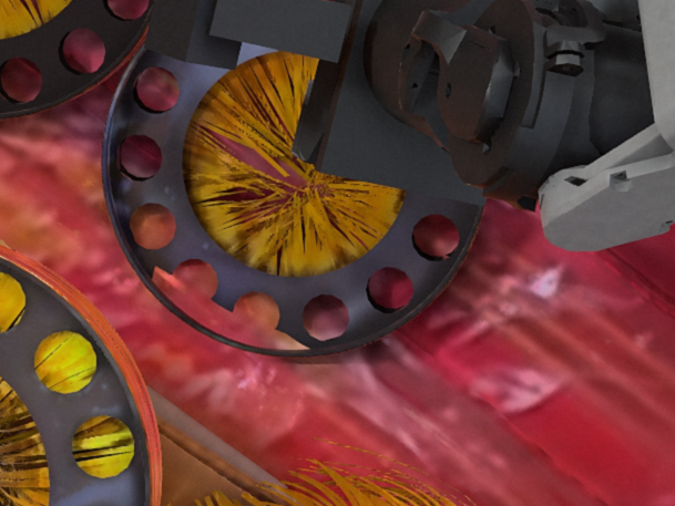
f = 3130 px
Which one is more in the foreground, the point at (456, 12) or the black holed ring at (197, 243)? Tell me briefly. Should be the point at (456, 12).
Give me the depth of the point at (294, 199). (in meters) Tell me briefly. 1.35m.
The point at (364, 350) is how far from the camera (meters)? Tell me briefly. Looks like 1.36m.
At what distance from the camera does the point at (400, 340) appear (meters)? Tell me briefly. It's roughly 1.36m from the lens.
What's the distance from my viewpoint to the point at (651, 420) (meters)? Tell me briefly. About 1.35m from the camera.
Estimate depth: the point at (254, 40). (in meters) Tell me briefly. Roughly 1.07m.
